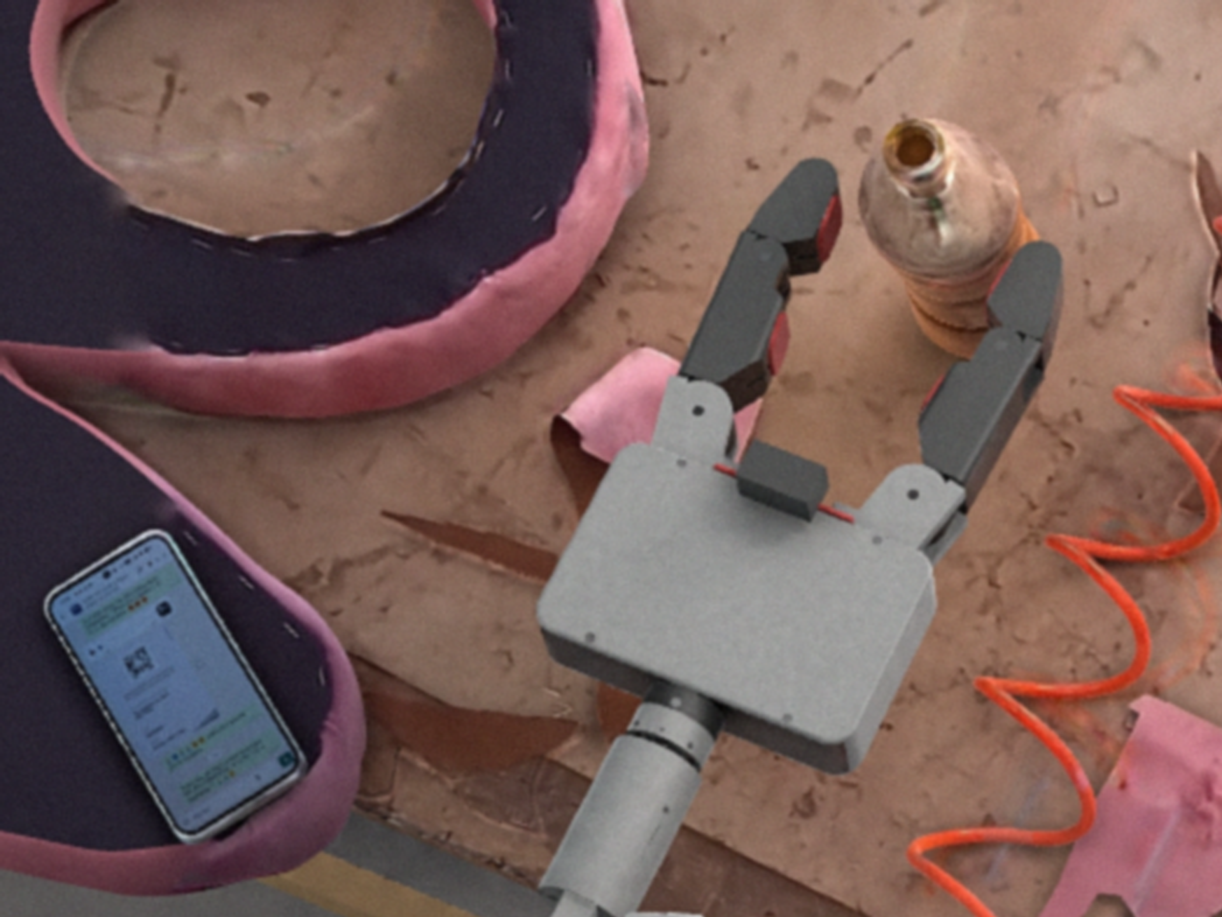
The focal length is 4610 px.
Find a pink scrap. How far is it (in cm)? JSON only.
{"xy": [1164, 794], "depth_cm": 246.2}
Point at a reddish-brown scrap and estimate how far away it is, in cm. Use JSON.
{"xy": [458, 745], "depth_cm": 252.2}
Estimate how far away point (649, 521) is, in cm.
232.4
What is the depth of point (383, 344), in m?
2.53
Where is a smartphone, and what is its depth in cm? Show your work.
Position in the image: (187, 757)
Opposite edges: (112, 724), (237, 648)
Size in pixels = sqrt((237 - 112)^2 + (724 - 648)^2) = 146 px
Physical size: about 7.7 cm
Distance from the camera = focal length * physical size / size in pixels = 4610 * 7.7 / 146 = 243.1 cm
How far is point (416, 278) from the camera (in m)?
2.54
